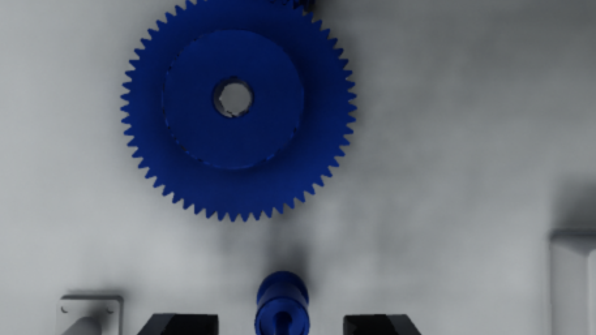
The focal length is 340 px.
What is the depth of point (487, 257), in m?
0.097
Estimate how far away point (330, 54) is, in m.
0.090
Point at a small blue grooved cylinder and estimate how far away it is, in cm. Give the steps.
Location: (282, 321)
Opposite edges: (255, 312), (308, 312)
Size in pixels = 308 - 255 = 53 px
Physical size ≈ 1.3 cm
Depth = focal length * physical size / size in pixels = 340 * 1.3 / 53 = 8.3 cm
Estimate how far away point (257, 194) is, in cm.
8.7
